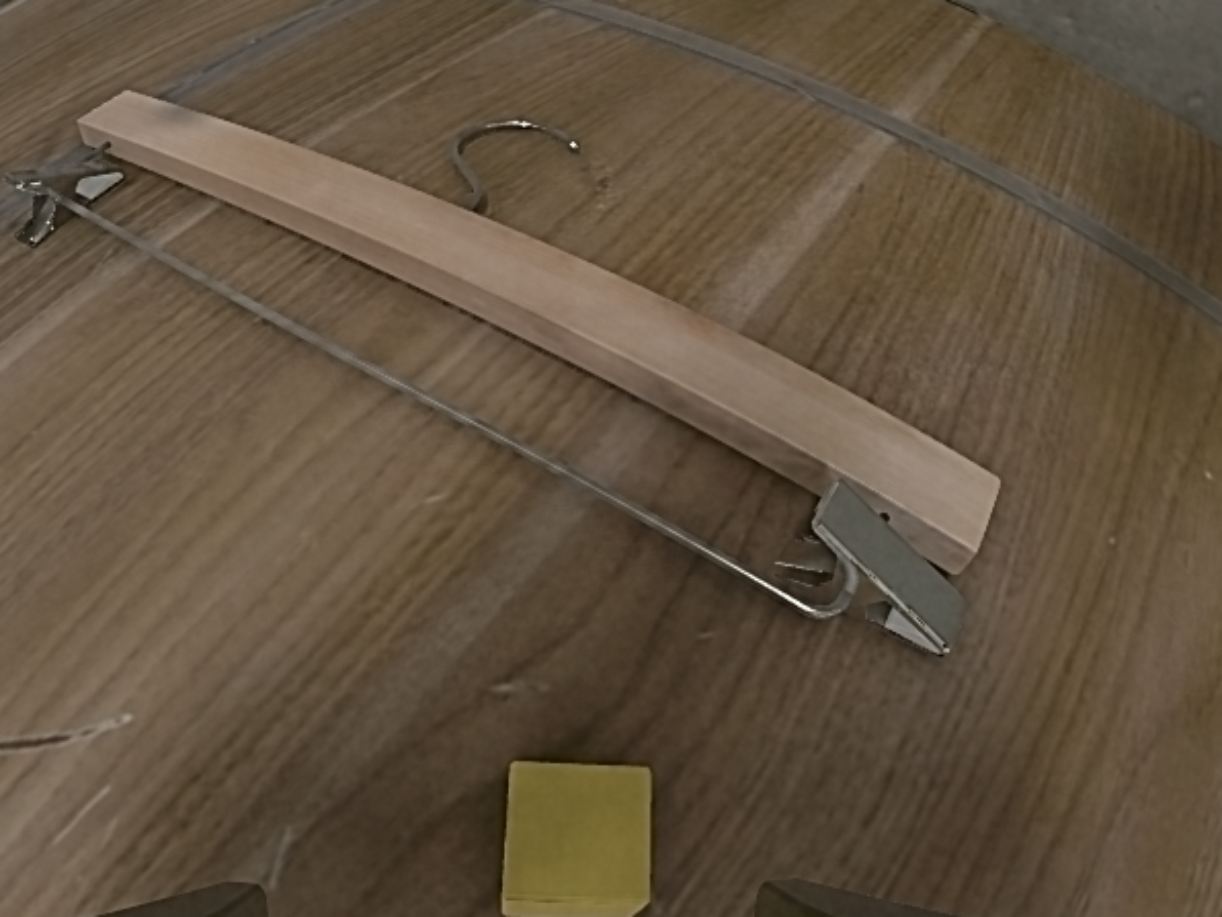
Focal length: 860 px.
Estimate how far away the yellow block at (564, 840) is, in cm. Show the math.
Real size ≈ 2.5 cm
Endpoints: (506, 838), (649, 843)
Apparent size = √((649 - 506)² + (843 - 838)²) = 143 px
Depth = focal length · real size / apparent size = 860 · 2.5 / 143 = 15.0 cm
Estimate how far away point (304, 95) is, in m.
0.319
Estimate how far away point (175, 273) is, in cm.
25.8
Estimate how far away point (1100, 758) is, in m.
0.170
